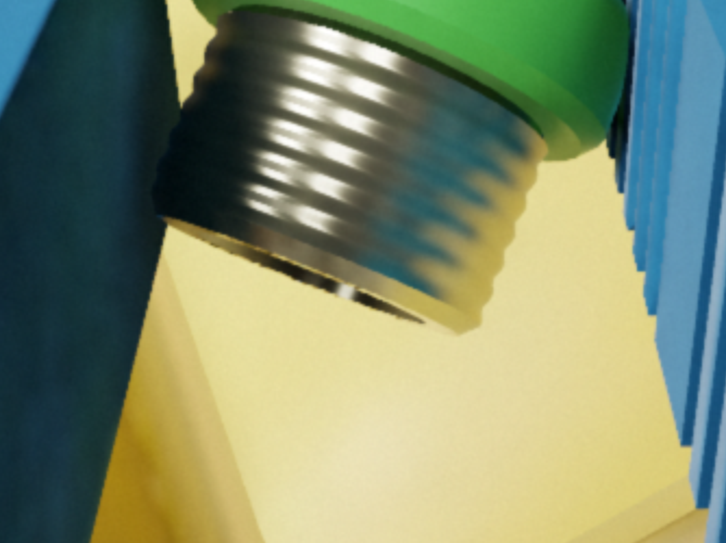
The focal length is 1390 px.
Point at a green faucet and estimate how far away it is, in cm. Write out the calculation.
Pixel: (368, 103)
Opposite edges: (206, 44), (617, 105)
Apparent size = √((617 - 206)² + (105 - 44)²) = 416 px
Real size ≈ 2.3 cm
Distance = focal length × real size / apparent size = 1390 × 2.3 / 416 = 7.7 cm
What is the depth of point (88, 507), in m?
0.061
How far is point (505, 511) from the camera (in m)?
0.220
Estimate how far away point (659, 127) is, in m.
0.068
